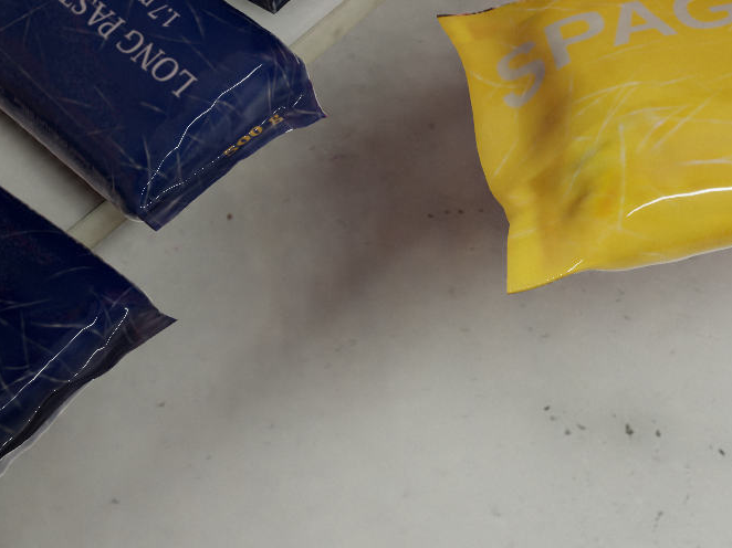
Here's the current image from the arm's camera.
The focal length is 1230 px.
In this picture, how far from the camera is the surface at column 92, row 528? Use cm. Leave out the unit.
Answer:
39.4
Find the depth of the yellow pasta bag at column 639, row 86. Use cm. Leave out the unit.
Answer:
29.6
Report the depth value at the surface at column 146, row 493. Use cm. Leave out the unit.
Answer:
39.9
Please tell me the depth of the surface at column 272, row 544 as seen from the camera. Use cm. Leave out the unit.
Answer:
38.9
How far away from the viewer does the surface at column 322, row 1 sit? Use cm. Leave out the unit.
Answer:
42.7
